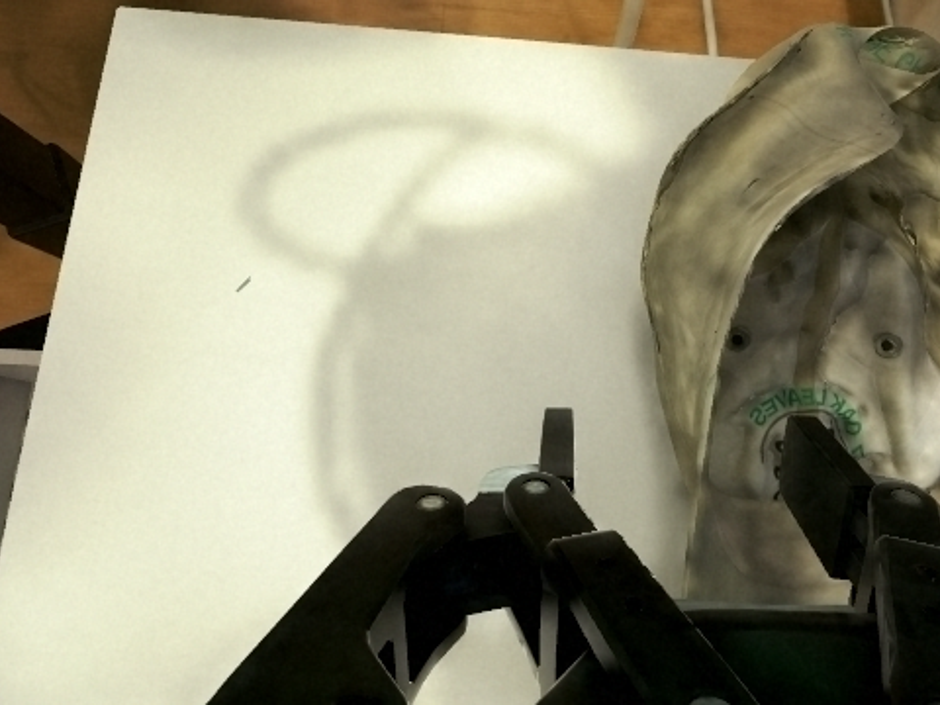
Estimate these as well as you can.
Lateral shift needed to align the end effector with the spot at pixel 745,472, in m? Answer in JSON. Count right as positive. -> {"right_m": 0.033}
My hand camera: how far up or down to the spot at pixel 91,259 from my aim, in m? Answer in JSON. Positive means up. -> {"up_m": 0.033}
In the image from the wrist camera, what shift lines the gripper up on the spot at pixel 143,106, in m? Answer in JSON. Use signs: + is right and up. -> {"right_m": -0.184, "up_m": 0.084}
